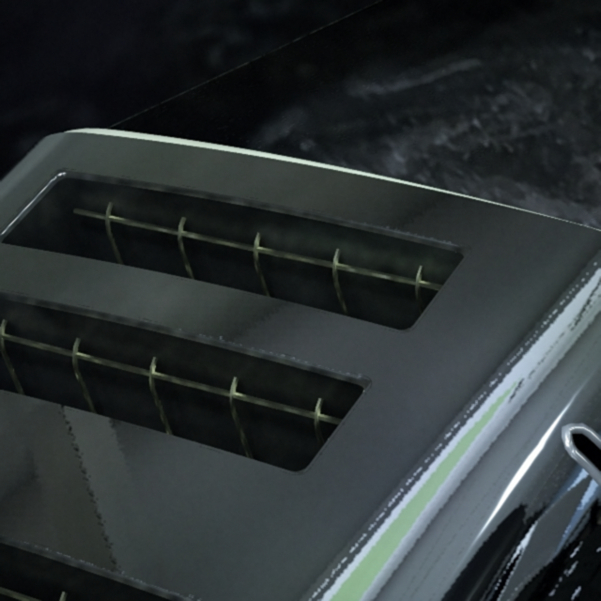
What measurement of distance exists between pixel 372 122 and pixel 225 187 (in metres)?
0.321

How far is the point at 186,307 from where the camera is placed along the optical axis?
564 mm

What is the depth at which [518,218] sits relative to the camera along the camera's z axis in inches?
22.12

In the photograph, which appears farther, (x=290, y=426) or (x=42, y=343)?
(x=42, y=343)

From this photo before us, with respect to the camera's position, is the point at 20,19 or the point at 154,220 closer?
the point at 154,220

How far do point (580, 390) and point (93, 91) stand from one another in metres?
0.457

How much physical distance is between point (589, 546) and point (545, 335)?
0.170 ft

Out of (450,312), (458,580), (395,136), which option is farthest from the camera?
(395,136)

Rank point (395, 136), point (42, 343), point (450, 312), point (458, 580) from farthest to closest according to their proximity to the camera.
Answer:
point (395, 136) > point (42, 343) > point (450, 312) > point (458, 580)

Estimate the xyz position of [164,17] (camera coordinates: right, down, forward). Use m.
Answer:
(-0.056, -0.116, 0.937)

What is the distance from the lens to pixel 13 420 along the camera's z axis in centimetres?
54.9

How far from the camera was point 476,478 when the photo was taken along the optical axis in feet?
1.653

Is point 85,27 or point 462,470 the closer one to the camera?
point 462,470

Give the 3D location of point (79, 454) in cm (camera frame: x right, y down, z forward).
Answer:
(-5.2, 3.6, 53.3)

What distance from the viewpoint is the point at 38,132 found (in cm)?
94.1

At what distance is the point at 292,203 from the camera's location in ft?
1.923

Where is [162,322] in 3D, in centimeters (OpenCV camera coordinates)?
(-3.4, 0.5, 56.2)

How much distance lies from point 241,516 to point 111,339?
8.8 centimetres

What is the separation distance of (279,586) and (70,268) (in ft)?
0.443

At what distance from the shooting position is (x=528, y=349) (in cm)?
52.8

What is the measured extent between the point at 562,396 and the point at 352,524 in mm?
60

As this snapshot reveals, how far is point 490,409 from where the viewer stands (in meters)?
0.516

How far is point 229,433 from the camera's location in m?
0.577
